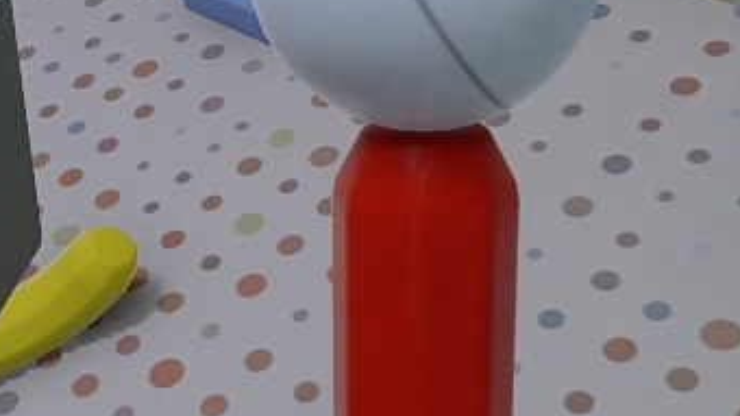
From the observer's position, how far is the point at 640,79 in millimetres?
367

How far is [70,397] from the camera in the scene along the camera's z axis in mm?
349

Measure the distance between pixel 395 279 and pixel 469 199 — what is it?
0.42 inches

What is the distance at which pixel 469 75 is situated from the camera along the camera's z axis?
0.126 m

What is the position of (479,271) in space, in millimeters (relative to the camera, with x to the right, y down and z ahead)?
(11, 6, 137)

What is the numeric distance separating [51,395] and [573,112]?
15.1 centimetres

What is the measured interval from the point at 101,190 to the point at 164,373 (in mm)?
81

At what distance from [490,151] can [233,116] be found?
279mm

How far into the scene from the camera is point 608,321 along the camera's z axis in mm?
313

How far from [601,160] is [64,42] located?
20.7 cm

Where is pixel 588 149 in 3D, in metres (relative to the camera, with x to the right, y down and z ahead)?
(0.055, -0.015, 0.354)

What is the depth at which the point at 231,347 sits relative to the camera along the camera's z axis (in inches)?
13.55

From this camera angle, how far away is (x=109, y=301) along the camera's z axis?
35.4cm

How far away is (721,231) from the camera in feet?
1.053

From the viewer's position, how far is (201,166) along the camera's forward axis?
1.312 feet

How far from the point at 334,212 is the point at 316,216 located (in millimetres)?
226

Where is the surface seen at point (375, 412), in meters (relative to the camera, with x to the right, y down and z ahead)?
(0.001, 0.020, 0.142)

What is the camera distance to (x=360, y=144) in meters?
0.140
